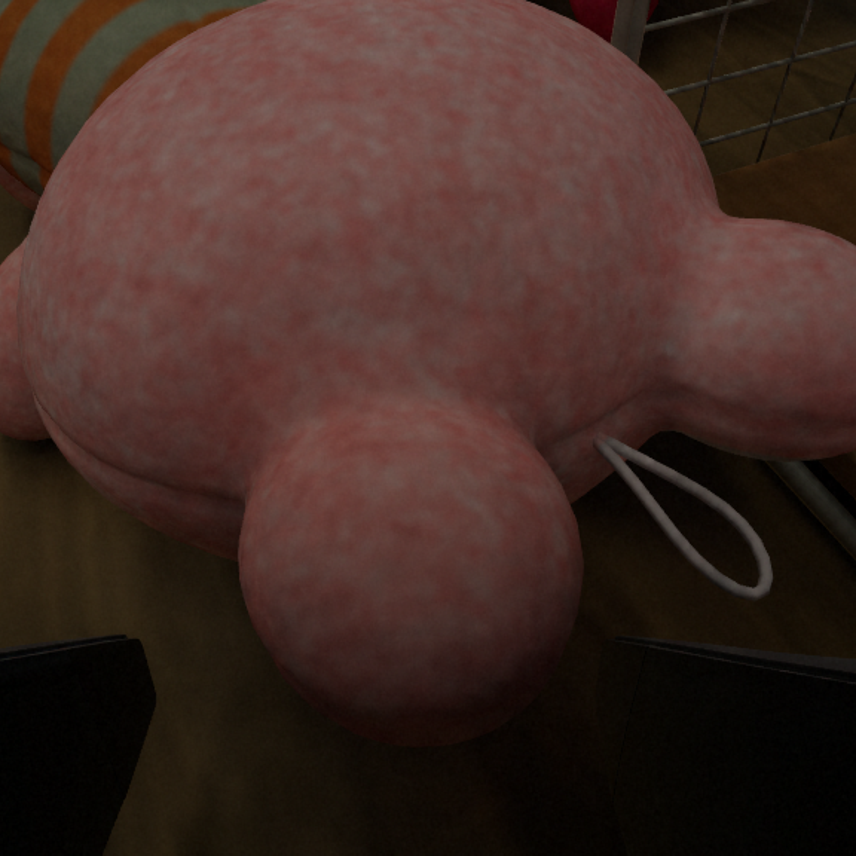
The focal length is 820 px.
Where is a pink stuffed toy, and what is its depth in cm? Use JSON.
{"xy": [326, 347], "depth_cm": 8.8}
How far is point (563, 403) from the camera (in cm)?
9.7
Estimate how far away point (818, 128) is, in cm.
23.0
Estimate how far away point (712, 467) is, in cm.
15.7
